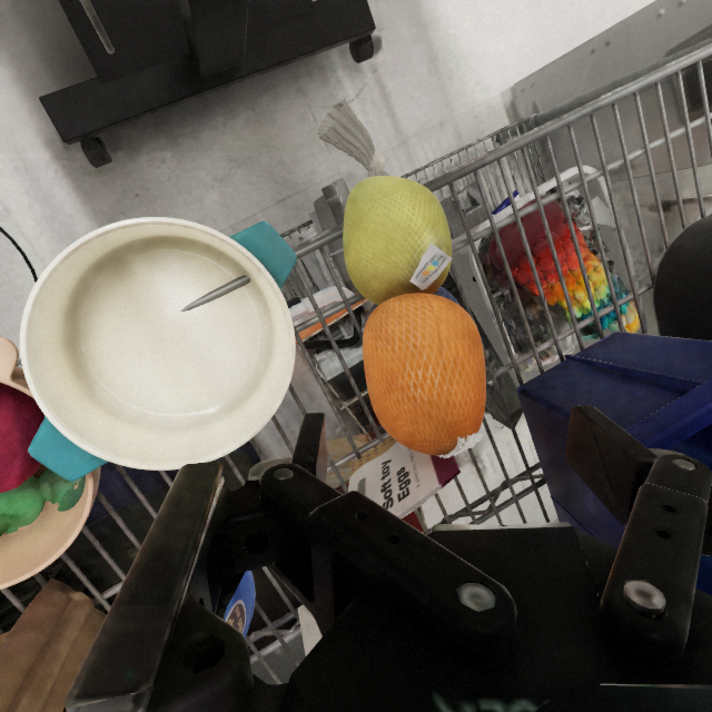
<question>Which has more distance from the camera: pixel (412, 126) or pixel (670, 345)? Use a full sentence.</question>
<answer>Of pixel (670, 345) and pixel (412, 126), the one with the larger depth is pixel (412, 126).</answer>
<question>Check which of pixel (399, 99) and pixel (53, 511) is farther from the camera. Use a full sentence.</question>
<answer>As for pixel (399, 99) and pixel (53, 511), the farther away is pixel (399, 99).</answer>
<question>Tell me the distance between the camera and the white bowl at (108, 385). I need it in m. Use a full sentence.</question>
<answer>The scene depth at the white bowl at (108, 385) is 0.265 metres.</answer>
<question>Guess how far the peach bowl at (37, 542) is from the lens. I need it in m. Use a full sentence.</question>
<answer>Along the camera's viewing axis, the peach bowl at (37, 542) is 0.255 metres out.</answer>
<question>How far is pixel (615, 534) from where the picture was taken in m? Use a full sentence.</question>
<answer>The estimated depth of pixel (615, 534) from the camera is 0.291 metres.</answer>
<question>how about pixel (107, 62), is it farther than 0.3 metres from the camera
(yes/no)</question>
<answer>Yes</answer>
